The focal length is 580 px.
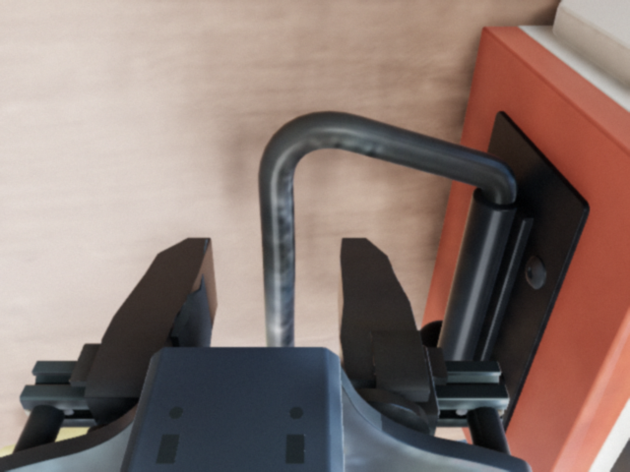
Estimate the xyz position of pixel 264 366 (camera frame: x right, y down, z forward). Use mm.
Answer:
(-7, 19, 85)

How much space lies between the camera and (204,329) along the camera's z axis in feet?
0.469

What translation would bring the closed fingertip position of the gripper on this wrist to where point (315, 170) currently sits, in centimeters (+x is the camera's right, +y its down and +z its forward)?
(1.1, -2.8, 1.9)

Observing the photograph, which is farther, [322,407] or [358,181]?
[358,181]

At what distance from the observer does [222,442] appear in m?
0.075

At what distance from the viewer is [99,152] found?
16.5 centimetres

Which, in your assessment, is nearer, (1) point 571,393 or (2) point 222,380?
(2) point 222,380

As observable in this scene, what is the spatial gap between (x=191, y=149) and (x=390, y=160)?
0.067 metres

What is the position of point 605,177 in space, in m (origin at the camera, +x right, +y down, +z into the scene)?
(0.054, -0.011, 0.108)

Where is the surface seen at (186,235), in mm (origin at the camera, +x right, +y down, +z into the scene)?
(-41, 0, 186)

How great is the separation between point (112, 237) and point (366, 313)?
94 mm

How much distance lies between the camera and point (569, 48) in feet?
0.473

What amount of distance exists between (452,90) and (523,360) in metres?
0.078

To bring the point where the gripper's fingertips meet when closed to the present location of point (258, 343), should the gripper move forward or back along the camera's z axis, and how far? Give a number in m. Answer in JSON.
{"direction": "forward", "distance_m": 0.061}

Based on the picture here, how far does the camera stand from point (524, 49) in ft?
0.468

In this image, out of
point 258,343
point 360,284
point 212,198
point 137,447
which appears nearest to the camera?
point 137,447

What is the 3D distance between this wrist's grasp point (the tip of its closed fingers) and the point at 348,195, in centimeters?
4.0

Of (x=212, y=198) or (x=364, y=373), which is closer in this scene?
(x=364, y=373)

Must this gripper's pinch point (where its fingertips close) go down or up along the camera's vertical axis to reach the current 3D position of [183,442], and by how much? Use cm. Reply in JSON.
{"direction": "down", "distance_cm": 1.8}

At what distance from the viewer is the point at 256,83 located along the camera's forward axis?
15.9 centimetres

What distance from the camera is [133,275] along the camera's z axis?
192 millimetres

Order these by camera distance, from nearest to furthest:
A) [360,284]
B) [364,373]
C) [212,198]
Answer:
[364,373], [360,284], [212,198]

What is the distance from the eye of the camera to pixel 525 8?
15.6 centimetres

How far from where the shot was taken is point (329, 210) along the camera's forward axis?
0.187 meters

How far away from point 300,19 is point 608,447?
12.6 centimetres

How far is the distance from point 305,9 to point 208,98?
0.116 feet

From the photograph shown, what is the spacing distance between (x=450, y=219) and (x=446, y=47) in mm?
55
